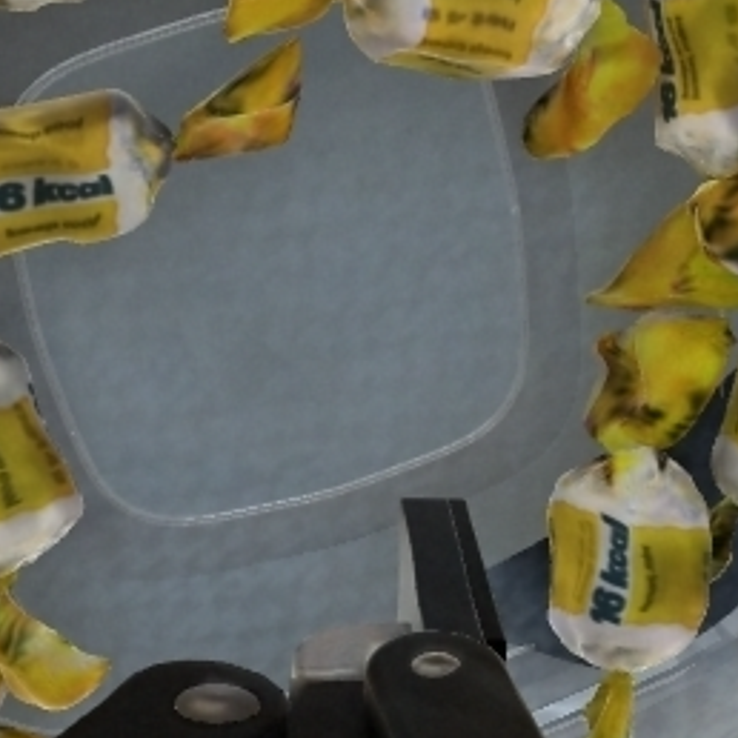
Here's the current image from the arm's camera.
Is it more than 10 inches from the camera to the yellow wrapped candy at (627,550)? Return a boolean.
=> false
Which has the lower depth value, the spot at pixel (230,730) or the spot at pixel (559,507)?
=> the spot at pixel (230,730)
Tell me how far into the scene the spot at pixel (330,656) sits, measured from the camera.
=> 5.4 inches
